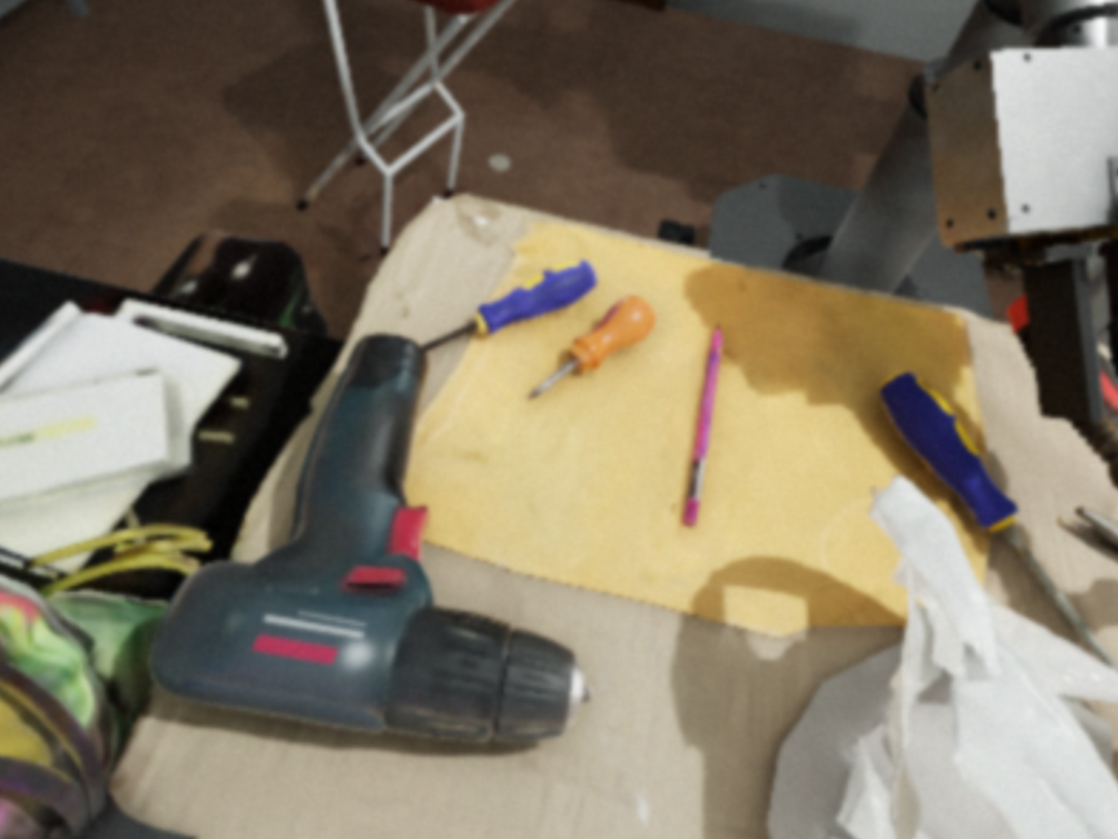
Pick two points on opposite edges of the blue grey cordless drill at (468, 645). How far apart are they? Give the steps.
Real span ≈ 15.7 cm
Edge pixels: (293, 518), (573, 722)
Span in the image = √((573 − 293)² + (722 − 518)²) = 346 px
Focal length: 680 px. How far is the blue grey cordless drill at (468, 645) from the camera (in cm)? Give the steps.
Depth = focal length × real span ÷ span in the image = 680 × 15.7 ÷ 346 = 30.9 cm
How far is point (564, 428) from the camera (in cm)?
40.8
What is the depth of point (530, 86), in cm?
204.4
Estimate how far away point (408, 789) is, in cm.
29.5
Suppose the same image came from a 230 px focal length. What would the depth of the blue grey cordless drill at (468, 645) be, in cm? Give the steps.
Depth = focal length × real span ÷ span in the image = 230 × 15.7 ÷ 346 = 10.4 cm
